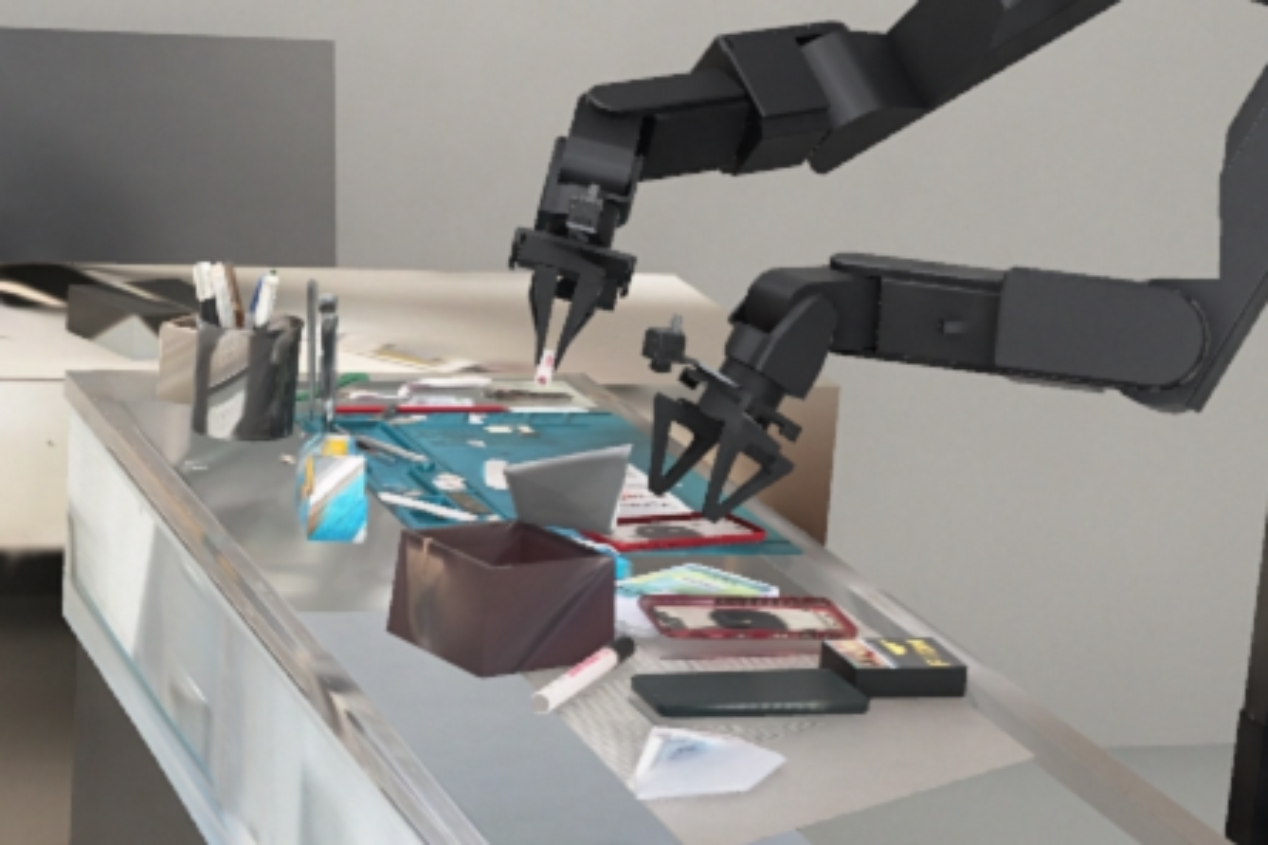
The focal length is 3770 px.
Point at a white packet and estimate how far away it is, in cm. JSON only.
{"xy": [729, 763], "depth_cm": 242.5}
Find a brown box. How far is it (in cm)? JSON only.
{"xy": [490, 607], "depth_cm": 258.4}
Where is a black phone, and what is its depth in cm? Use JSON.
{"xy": [703, 689], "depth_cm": 257.4}
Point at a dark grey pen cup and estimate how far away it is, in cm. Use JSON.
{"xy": [245, 368], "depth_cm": 318.0}
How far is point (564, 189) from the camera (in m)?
3.101
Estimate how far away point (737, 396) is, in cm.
296.7
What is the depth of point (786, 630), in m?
2.722
